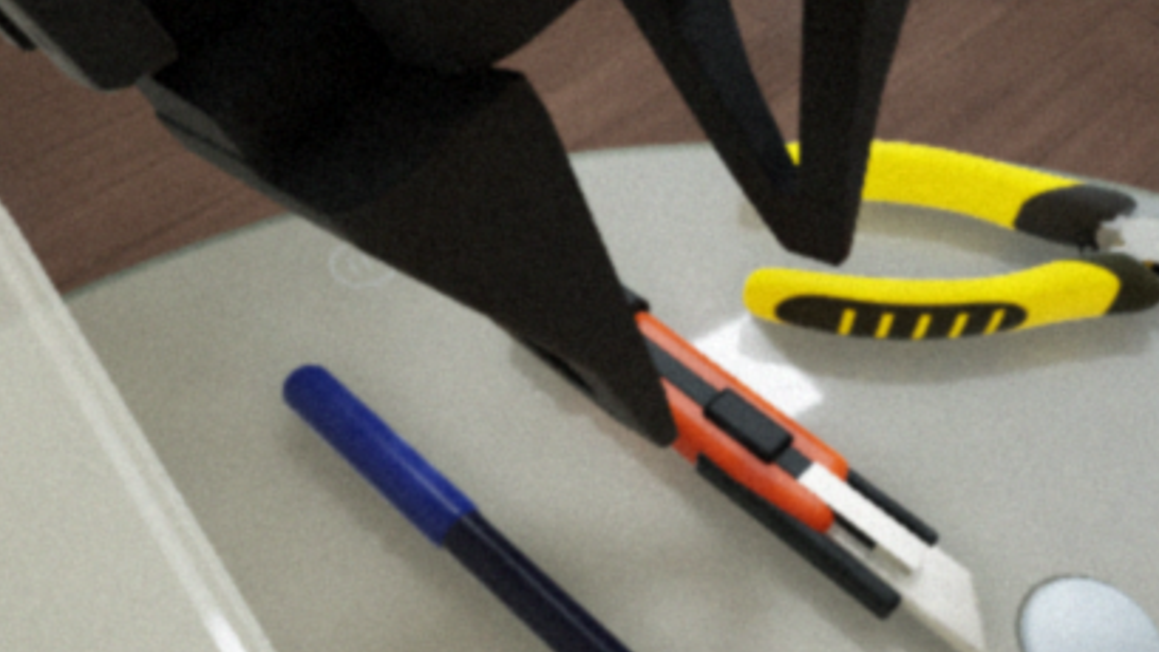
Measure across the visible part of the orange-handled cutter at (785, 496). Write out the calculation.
Physical size ≈ 2.2 cm
Endpoints: (762, 526), (827, 445)
Size in the image = √((827 − 762)² + (526 − 445)²) = 104 px
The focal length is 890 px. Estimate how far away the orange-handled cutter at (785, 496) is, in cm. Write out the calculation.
Depth = focal length × physical size / size in the image = 890 × 2.2 / 104 = 18.8 cm
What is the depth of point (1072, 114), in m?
1.412
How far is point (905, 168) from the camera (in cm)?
22.6
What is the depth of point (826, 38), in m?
0.117
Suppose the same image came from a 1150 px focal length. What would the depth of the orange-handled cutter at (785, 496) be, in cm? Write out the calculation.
Depth = focal length × physical size / size in the image = 1150 × 2.2 / 104 = 24.3 cm
